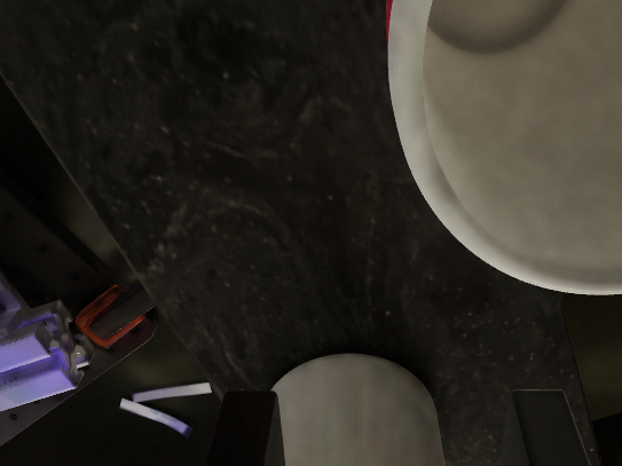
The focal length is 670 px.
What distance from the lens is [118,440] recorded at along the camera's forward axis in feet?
1.72

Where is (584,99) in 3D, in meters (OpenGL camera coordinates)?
(0.080, 0.038, -0.201)

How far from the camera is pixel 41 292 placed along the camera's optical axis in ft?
1.49

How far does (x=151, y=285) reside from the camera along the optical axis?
0.32 metres

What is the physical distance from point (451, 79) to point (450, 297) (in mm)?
130

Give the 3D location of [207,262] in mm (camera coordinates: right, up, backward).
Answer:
(-46, -16, -315)

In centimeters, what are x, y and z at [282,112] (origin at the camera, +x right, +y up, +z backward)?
(-1.0, 4.5, -28.5)

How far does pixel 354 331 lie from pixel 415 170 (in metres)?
0.21

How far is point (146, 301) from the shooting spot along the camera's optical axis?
0.42m

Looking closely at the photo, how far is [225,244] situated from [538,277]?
0.651ft

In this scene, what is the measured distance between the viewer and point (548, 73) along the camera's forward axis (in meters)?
0.23

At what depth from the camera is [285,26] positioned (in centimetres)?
27.1

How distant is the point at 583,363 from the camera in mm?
577

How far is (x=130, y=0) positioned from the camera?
0.27 m

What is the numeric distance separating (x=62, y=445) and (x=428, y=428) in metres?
0.34

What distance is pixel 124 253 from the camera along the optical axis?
315 millimetres
